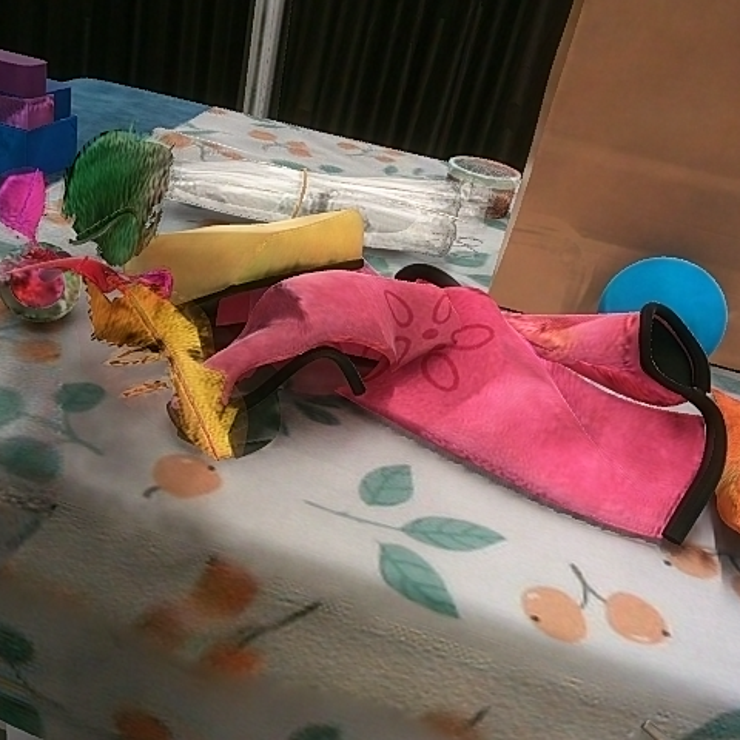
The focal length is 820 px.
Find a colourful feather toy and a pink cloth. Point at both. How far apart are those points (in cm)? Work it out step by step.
Colourful feather toy: pixel (125, 174), depth ≈ 28.4 cm
Pink cloth: pixel (558, 426), depth ≈ 32.7 cm
Gap across the image ≈ 18.7 cm
Depth gap = 32.7 - 28.4 = 4.3 cm
Total distance = √(gap across the image² + depth gap²) = √(18.7² + 4.3²) = 19.2 cm
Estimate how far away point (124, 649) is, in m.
0.31
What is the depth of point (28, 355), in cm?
36.4
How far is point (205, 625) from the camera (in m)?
0.29
